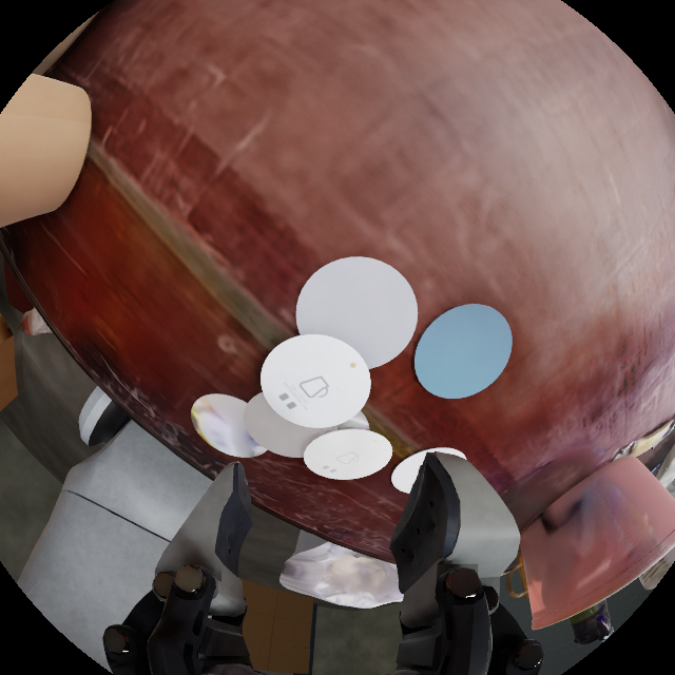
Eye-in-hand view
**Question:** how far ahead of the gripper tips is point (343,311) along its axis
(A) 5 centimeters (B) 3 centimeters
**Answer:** A

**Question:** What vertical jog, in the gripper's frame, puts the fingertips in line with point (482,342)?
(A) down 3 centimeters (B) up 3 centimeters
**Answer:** B

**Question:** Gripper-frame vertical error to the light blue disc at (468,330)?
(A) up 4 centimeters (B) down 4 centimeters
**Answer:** A

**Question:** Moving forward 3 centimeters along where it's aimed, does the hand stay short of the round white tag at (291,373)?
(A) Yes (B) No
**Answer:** A

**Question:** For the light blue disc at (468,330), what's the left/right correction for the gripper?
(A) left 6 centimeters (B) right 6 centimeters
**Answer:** B

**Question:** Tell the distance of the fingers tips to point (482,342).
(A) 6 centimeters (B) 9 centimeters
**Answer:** B

